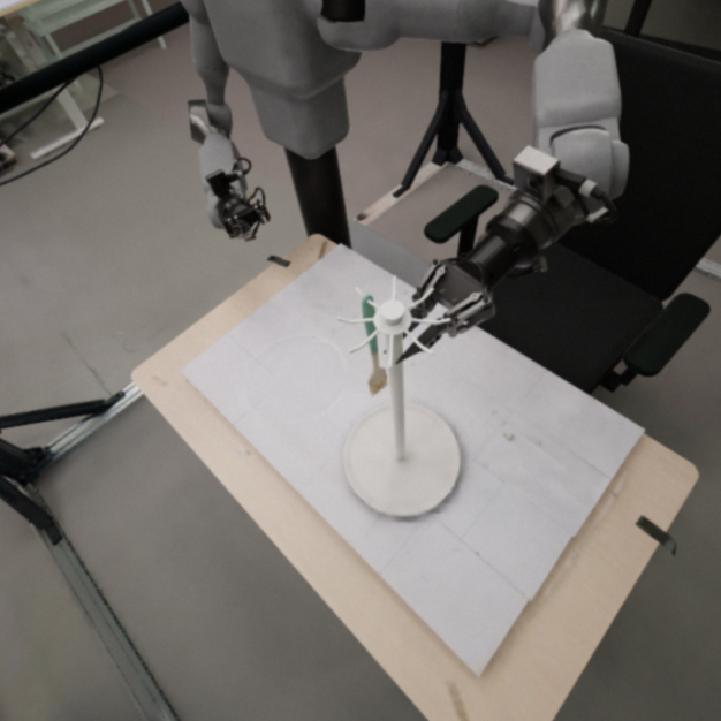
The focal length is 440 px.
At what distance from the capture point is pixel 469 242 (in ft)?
4.14

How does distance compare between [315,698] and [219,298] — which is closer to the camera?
[315,698]

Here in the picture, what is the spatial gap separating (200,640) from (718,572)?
1.44 meters

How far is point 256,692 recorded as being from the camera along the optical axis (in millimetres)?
1149

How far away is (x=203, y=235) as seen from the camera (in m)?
2.16

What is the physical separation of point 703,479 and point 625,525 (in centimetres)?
84.4

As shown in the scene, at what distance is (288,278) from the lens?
1.10m

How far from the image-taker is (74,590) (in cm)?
131.2

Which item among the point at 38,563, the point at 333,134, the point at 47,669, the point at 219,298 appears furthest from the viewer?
the point at 219,298

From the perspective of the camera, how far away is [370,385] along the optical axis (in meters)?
0.60

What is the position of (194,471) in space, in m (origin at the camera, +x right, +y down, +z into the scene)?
(-0.574, 0.383, 1.498)

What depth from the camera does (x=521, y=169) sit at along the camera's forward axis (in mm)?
434

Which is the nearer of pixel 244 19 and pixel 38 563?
pixel 244 19

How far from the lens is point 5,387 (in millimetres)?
1779

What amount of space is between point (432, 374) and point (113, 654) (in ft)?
3.92

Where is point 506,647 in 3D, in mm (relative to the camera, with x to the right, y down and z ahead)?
(217, 428, 650)

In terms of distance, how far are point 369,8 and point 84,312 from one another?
5.991 feet
